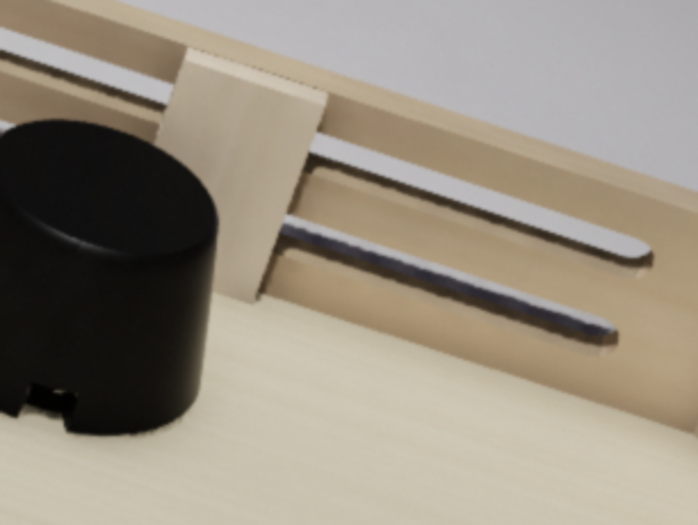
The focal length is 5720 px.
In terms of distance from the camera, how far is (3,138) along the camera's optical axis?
1.104 m

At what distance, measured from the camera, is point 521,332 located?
45.71 inches

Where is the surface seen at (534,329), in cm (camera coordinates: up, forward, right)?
(-1.4, 116.3, 3.8)

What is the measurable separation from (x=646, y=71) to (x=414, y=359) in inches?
6.42

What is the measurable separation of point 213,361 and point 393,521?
0.178 feet

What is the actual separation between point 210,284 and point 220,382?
0.029 meters

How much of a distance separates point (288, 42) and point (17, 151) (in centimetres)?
16.6

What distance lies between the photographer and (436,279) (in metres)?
1.192

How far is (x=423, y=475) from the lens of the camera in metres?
1.123

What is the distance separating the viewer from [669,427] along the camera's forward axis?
3.830 ft

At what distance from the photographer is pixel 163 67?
44.76 inches

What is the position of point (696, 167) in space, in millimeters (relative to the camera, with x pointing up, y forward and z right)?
(21, 1268, 77)

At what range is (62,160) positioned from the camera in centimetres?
110.4

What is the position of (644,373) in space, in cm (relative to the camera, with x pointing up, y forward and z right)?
(-2.2, 116.2, 6.0)

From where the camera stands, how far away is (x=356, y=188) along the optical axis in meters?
1.147

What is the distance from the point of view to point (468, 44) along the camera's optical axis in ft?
4.209

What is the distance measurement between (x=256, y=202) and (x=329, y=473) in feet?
0.208
